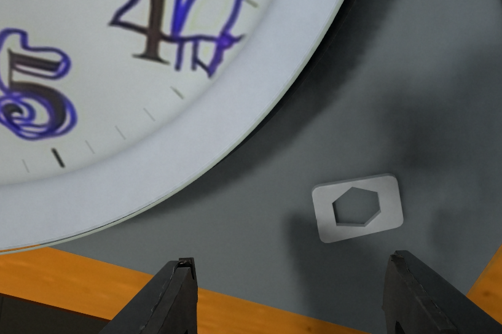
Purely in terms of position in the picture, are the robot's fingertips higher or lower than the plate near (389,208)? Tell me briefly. In the picture, the robot's fingertips appear lower than the plate near (389,208).
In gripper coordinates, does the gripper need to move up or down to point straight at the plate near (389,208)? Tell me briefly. The gripper should go down.
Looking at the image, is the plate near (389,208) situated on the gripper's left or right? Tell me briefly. Right, that's it.
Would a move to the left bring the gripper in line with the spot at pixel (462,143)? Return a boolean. false
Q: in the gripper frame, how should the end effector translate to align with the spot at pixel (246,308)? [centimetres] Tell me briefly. 1.3 cm left and 8.1 cm down, then it's aligned.
